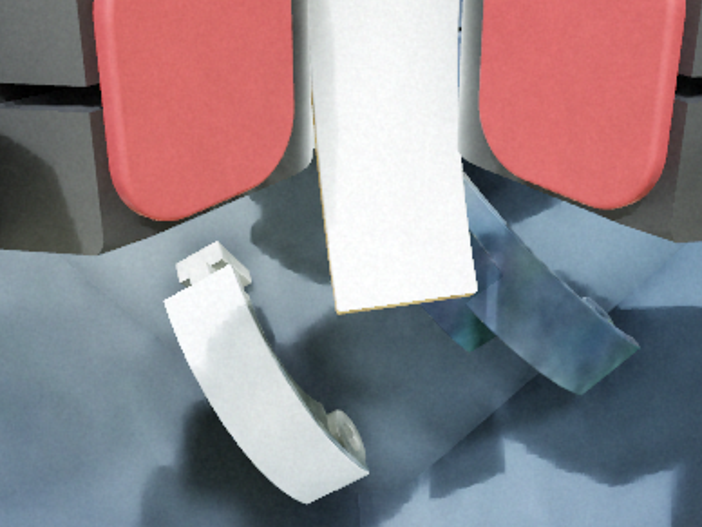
**Question:** Is the white curved bracket at [270, 440] or is the spot at pixel [467, 111] the farther one from the camera?
**Answer:** The white curved bracket at [270, 440]

**Question:** Is the spot at pixel [549, 279] in excess of 6 inches from the lens? Write 1 for yes and 0 for no.
**Answer:** 1

**Question:** closer to camera: the spot at pixel [194, 482] or the spot at pixel [55, 96]?
**Answer:** The spot at pixel [55, 96]

**Question:** Report the depth value at the spot at pixel [208, 216]. In inches, please.
**Answer:** About 11.1 inches

**Question:** What's nearer the camera in this picture, the spot at pixel [216, 194] or the spot at pixel [429, 60]?
**Answer:** The spot at pixel [216, 194]

**Question:** Based on this photo, what's the distance between the white curved bracket at [270, 440] and the spot at pixel [55, 96], in inches?
**Answer:** About 6.4 inches

